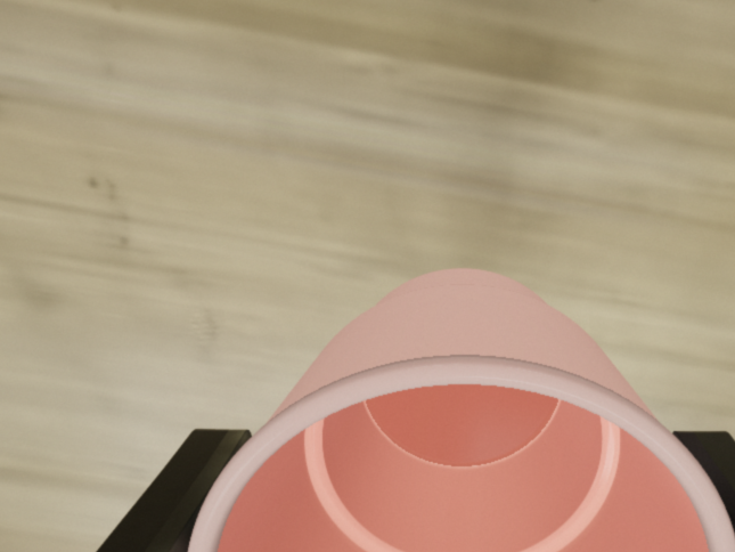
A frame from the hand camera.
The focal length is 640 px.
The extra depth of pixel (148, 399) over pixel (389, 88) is 31 millimetres.
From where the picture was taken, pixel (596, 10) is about 149 millimetres away.
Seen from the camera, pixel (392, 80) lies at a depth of 160 millimetres.
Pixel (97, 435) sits 198 millimetres from the camera.
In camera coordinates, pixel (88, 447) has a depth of 199 millimetres.
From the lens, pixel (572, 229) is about 162 millimetres away.
